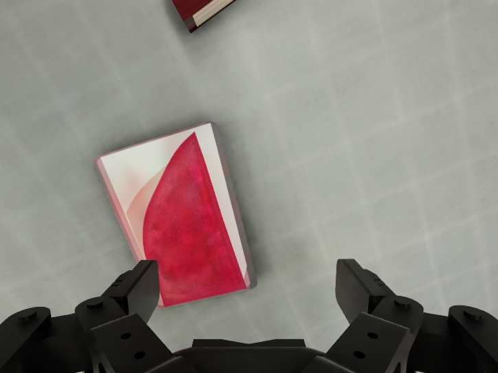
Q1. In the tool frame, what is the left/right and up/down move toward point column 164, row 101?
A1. 52 mm to the left, 89 mm up

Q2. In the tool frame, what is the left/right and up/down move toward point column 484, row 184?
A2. 176 mm to the right, 33 mm up

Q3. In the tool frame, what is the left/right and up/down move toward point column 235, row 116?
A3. 8 mm to the left, 80 mm up

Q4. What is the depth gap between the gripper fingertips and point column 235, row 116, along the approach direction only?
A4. about 60 mm

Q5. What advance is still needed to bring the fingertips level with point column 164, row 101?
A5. about 55 mm

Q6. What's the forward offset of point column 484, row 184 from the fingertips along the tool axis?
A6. about 81 mm

